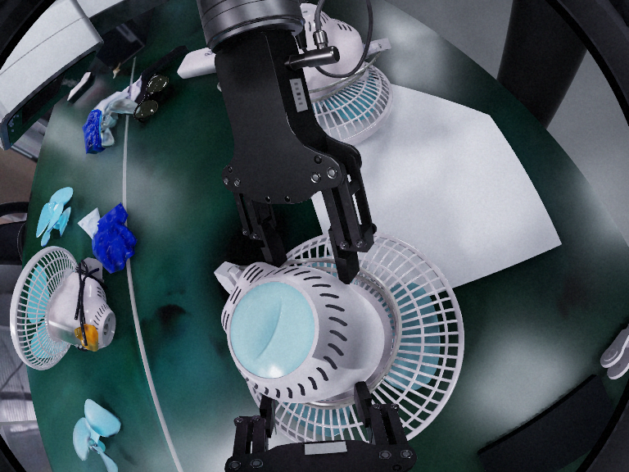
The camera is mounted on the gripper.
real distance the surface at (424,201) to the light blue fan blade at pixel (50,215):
802 mm
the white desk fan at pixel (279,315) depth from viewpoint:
146 mm
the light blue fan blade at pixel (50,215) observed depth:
524 mm
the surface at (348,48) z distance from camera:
288 mm
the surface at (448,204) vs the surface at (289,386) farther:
the surface at (448,204)
